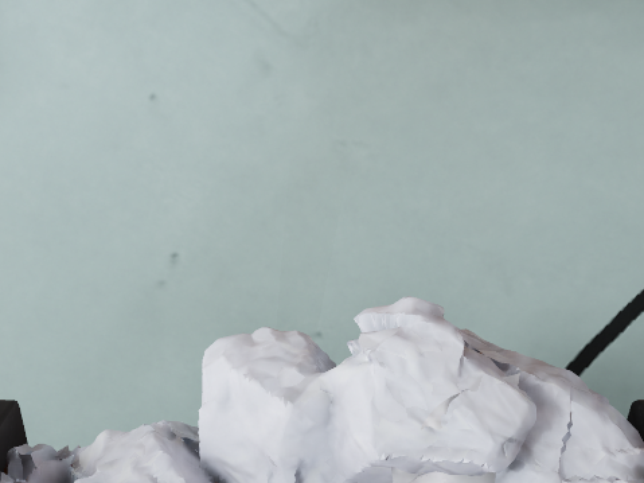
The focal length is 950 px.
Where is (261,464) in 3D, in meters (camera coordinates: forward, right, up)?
(0.091, -0.006, -0.022)

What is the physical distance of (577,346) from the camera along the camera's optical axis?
0.167m

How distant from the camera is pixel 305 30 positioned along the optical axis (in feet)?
0.470

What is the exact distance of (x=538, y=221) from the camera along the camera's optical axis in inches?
6.19

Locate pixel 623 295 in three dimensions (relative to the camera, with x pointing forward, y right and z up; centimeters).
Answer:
(16.3, 5.1, -0.9)

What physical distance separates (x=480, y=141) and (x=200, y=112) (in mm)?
44

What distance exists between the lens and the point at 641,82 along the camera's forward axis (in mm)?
148

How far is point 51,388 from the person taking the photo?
0.552 feet

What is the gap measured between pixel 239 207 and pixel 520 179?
0.045m

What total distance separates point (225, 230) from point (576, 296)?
0.198 ft

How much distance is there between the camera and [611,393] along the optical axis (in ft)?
0.562

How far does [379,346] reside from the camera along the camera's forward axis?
8.8 cm

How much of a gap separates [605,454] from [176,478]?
0.135 feet

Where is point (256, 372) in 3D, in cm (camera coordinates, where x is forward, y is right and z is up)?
(9.3, -0.7, -1.3)

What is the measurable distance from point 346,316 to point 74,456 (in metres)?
0.072

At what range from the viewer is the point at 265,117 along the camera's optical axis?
0.149m

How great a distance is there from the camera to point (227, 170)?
15.2cm
